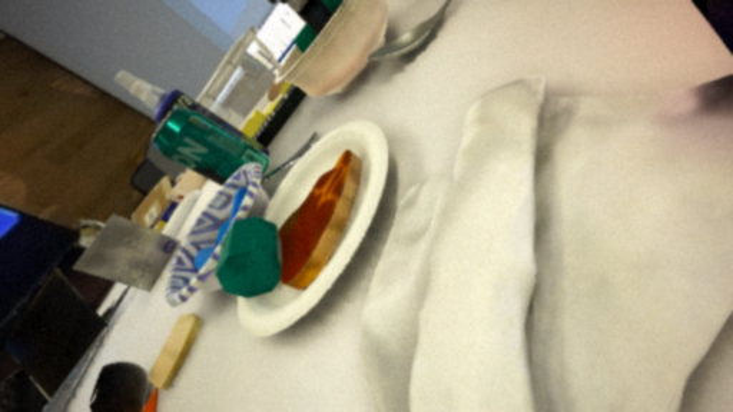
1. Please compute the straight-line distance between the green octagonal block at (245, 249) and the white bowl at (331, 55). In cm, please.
18.8 centimetres.
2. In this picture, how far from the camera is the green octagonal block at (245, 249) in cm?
16.9 centimetres.
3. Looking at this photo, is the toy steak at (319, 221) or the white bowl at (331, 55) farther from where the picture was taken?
The white bowl.
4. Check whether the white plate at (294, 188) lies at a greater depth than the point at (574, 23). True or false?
True.
